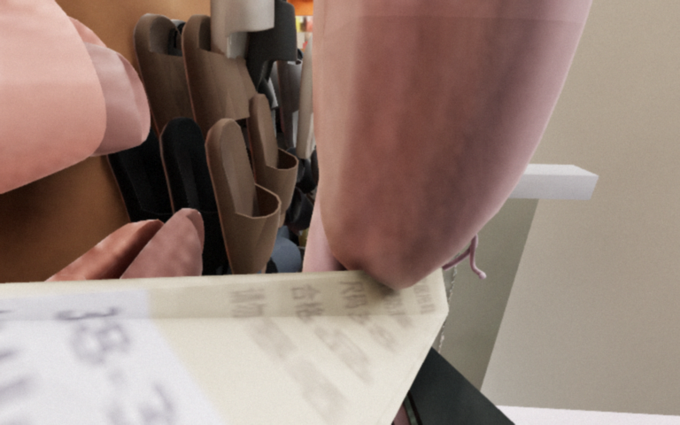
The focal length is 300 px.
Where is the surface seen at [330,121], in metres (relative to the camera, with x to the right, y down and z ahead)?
(-0.002, -0.018, 0.059)

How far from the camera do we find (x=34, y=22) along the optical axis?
0.429 ft

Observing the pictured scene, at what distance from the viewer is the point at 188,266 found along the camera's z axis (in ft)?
0.700

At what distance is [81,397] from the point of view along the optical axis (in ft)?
0.075

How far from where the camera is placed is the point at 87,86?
0.151 metres

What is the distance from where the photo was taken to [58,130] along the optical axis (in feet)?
0.465

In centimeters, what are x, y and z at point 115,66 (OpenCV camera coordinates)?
(-16.5, -10.7, 22.0)

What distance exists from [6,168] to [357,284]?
0.549ft

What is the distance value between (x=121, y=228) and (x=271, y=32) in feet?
1.284

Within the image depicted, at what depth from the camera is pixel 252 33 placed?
0.466 m

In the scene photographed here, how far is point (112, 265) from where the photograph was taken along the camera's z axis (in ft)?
0.585

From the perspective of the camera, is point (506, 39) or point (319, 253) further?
point (319, 253)

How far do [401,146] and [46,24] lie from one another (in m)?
0.189

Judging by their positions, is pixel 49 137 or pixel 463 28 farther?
pixel 49 137

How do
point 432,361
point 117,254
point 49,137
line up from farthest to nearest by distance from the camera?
point 117,254 → point 49,137 → point 432,361

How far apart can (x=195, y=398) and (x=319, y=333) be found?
0.054ft

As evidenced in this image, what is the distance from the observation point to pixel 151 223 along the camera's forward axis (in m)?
0.223

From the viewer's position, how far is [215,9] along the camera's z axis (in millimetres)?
388

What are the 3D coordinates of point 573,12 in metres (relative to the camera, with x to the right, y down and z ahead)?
(0.024, -0.020, 0.031)

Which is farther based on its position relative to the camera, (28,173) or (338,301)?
(28,173)

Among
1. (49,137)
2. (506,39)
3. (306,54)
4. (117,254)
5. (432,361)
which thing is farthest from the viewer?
(306,54)

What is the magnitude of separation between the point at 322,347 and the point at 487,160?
2.9 cm

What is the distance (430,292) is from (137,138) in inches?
10.88
